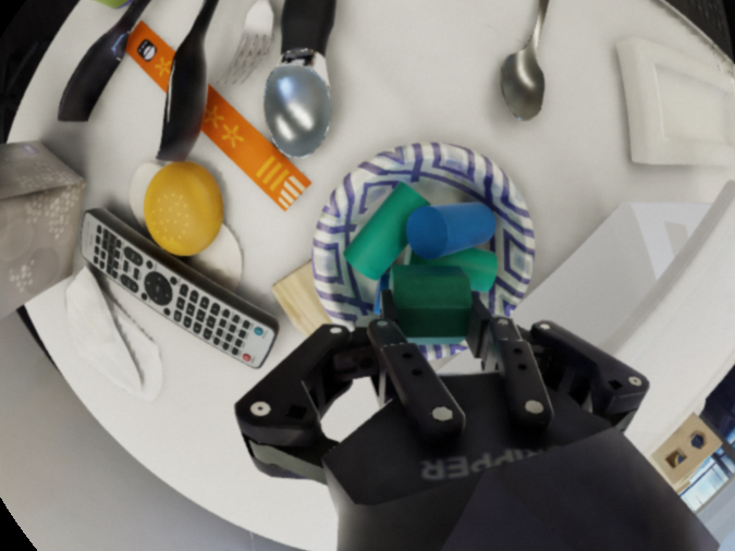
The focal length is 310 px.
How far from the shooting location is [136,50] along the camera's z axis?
154mm

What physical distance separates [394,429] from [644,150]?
0.942 feet

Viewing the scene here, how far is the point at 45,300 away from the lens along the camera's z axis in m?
0.240

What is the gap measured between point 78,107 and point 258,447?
0.983 ft

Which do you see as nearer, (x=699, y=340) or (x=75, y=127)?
(x=699, y=340)

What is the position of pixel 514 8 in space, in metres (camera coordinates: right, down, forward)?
(0.108, -0.203, 0.153)

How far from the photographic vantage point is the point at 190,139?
0.542ft

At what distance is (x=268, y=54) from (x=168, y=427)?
0.409 metres

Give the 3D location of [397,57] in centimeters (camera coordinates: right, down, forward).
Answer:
(1.9, -14.8, 17.3)

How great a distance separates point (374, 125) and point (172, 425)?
0.391 meters

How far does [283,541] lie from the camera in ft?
1.397

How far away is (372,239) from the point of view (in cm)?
18.4

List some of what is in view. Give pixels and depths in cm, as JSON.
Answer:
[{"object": "green prism block", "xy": [418, 295], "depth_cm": 14.8}, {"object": "green cylinder", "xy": [387, 236], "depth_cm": 18.2}, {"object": "grey remote control", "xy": [210, 303], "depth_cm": 21.2}, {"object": "white low tray", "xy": [705, 120], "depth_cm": 16.0}, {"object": "silver fork", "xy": [264, 16], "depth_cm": 15.4}]

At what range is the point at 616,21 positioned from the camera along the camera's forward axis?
143 mm

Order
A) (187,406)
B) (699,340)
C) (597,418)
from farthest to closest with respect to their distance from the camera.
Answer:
(187,406), (699,340), (597,418)

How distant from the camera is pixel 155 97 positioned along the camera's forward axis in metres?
0.176

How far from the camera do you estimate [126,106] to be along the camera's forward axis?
17.5 centimetres

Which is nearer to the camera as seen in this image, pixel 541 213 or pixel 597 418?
pixel 597 418
